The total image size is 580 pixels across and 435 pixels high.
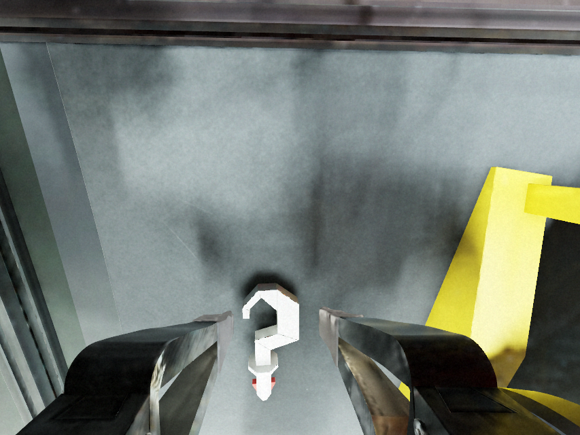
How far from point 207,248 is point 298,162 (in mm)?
78

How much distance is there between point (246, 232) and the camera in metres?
0.127

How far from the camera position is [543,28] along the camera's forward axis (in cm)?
9.3

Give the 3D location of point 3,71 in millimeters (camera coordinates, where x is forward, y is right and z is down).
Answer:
(95, -148, -75)

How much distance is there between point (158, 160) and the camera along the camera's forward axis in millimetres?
111

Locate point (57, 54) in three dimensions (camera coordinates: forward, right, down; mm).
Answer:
(93, -115, -81)

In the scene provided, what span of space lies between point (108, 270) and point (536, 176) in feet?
0.860

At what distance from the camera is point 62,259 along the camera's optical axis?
12.4cm

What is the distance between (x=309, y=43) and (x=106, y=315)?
0.209 m

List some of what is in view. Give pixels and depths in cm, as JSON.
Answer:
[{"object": "hanger", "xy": [286, 310], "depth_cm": 13.2}]

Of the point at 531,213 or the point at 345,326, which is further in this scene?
the point at 531,213

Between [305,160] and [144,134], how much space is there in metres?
0.090

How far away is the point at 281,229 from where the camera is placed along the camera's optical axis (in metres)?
0.128

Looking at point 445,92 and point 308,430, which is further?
point 308,430

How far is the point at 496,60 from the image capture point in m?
0.112

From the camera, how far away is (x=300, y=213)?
0.126 m

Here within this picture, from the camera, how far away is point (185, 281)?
0.133 m
